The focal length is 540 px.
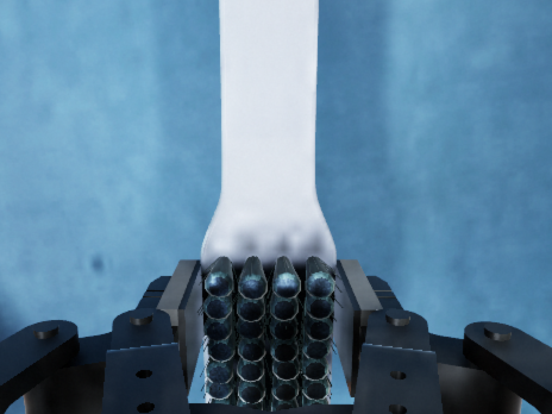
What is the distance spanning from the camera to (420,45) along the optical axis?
0.203m

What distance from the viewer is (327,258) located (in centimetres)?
14.8

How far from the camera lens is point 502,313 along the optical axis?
22.9 cm

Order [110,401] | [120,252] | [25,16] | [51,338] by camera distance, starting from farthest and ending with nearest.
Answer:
[120,252] → [25,16] → [51,338] → [110,401]

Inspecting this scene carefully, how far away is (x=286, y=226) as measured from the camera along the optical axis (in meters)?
0.145

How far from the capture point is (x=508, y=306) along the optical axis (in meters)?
0.229

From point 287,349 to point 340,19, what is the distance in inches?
4.91

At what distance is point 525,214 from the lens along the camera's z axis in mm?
219

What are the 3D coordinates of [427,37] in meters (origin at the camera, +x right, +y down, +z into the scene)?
(0.056, -0.063, 0.202)

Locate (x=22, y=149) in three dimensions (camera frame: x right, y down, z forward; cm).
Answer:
(-10.2, -2.3, 21.0)

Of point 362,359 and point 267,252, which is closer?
point 362,359

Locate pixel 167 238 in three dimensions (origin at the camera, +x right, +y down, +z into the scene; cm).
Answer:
(-4.5, 1.3, 22.0)

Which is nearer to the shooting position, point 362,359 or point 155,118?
point 362,359

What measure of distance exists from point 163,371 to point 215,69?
144mm

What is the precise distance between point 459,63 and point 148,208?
133mm

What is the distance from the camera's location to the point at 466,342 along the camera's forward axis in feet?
0.352

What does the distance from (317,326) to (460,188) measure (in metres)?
0.109

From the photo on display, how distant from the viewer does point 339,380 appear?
0.236m

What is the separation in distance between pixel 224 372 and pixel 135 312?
0.037 metres

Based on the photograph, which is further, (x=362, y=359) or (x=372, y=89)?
(x=372, y=89)

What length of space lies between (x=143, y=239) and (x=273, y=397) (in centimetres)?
9.9

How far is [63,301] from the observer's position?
0.226 meters

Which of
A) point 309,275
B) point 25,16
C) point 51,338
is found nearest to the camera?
point 51,338
